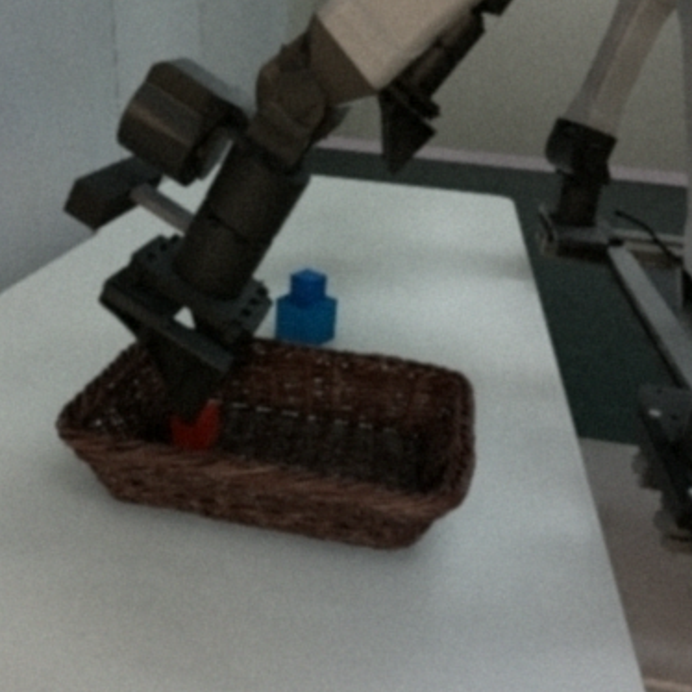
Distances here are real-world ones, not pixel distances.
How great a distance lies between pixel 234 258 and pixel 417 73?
0.499m

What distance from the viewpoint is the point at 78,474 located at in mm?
540

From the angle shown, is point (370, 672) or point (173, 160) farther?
point (173, 160)

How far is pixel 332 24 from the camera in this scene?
0.375 m

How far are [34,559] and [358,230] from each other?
0.817 meters

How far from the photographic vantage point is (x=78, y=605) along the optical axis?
43.0cm

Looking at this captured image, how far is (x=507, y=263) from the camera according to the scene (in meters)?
1.070

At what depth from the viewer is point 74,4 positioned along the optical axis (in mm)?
940

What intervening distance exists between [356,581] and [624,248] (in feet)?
2.369

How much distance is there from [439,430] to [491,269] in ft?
1.717

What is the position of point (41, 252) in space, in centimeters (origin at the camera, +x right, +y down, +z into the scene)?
(-43.5, -13.5, 95.9)

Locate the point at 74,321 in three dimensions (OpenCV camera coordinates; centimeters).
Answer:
(-31.2, -3.0, 77.5)

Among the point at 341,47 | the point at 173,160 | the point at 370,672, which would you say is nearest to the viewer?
the point at 341,47

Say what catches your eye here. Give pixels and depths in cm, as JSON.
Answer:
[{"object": "dark brown woven basket", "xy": [235, 467], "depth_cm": 44.8}]

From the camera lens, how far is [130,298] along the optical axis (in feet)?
1.486

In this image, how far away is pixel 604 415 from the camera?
7.020 feet

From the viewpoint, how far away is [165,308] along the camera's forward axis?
47.1 centimetres

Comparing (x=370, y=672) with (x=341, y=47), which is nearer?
(x=341, y=47)
